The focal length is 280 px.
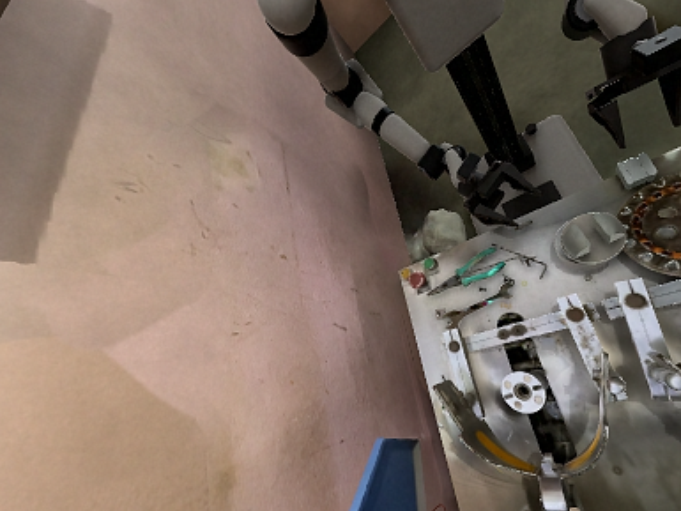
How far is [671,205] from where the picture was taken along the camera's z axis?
0.343m

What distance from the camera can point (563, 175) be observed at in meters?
0.966

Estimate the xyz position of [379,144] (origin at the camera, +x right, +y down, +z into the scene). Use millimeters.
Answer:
(334, -796, 2045)

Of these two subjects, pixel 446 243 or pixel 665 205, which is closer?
pixel 665 205

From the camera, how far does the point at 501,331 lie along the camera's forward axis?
1.452ft

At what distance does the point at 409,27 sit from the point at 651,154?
116.8cm

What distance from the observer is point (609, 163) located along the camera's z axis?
40.24 inches

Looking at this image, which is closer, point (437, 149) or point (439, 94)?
point (437, 149)

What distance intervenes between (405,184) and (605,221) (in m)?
1.490

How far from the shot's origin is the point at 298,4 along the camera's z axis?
416mm

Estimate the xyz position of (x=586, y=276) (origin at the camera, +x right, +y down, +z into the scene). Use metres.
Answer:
(0.418, 0.037, 0.400)

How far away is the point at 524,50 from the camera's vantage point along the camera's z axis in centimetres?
142.5

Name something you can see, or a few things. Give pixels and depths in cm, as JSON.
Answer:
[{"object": "silver slotted cylindrical fixture", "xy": [593, 239], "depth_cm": 37.0}, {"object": "grey grooved block", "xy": [625, 170], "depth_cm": 38.9}, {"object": "metal fixture", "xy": [575, 319], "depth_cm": 36.0}, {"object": "wound copper stator ring", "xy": [678, 214], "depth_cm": 33.3}]

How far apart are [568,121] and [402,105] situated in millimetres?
1086

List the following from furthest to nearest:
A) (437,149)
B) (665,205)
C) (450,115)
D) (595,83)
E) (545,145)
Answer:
(450,115) > (595,83) > (545,145) > (437,149) > (665,205)

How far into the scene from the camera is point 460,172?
0.459m

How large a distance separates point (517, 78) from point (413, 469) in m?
1.840

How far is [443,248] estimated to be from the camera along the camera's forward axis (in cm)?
129.2
